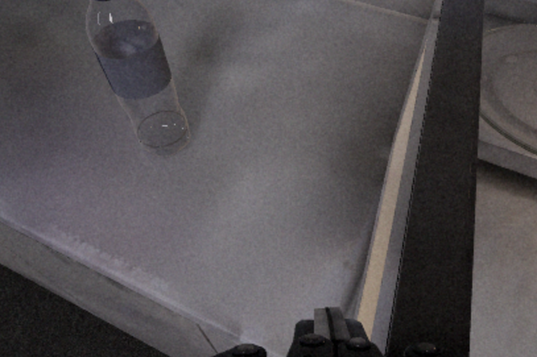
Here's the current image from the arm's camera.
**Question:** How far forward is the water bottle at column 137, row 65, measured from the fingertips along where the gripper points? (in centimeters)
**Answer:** Something like 20.0 centimeters.

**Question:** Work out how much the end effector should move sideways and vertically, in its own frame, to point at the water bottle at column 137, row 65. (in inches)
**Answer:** You'd move 6.7 inches left and 6.9 inches up.

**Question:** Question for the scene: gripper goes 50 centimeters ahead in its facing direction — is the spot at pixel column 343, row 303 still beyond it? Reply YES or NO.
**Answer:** NO

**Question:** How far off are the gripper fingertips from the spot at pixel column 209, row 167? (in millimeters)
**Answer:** About 350 millimeters from the spot at pixel column 209, row 167.

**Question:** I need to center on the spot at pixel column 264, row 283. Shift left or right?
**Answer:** Pretty sure it's left.

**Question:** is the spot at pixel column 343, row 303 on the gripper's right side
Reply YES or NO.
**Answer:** YES

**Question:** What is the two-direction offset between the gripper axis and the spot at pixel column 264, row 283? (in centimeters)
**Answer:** It's 5.3 centimeters left and 3.6 centimeters down in the gripper's frame.

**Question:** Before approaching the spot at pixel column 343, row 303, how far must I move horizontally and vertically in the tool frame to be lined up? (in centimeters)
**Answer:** In the end effector's frame, pointing the fingers straight at the spot at pixel column 343, row 303 calls for a shift of 2.5 centimeters right and 5.2 centimeters down.

